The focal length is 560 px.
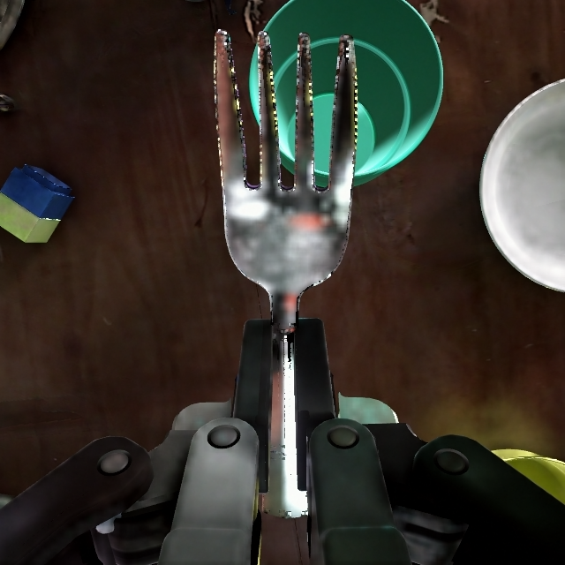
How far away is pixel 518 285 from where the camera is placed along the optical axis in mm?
393

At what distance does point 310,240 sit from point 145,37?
327mm

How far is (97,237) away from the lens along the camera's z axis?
1.318 feet

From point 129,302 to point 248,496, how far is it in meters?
0.333

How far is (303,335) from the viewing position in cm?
13.2

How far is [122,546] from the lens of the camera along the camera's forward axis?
0.095 meters

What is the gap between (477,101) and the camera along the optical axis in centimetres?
38.6

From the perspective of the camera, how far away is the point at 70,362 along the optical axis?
1.341 ft

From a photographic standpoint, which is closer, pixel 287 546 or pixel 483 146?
pixel 483 146

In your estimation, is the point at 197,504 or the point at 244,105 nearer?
the point at 197,504

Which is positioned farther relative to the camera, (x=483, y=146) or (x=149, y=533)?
(x=483, y=146)

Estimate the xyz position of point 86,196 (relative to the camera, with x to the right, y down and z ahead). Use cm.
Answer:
(-13.9, -6.1, 40.0)

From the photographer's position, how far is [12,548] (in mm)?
81

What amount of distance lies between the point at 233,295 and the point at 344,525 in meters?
0.321

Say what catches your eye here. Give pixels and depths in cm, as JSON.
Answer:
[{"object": "silver fork", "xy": [269, 244], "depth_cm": 12.6}]

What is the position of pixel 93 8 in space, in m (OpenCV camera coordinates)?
(-0.131, -0.190, 0.391)

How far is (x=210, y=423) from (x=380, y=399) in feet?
1.036

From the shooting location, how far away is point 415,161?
39.0 centimetres
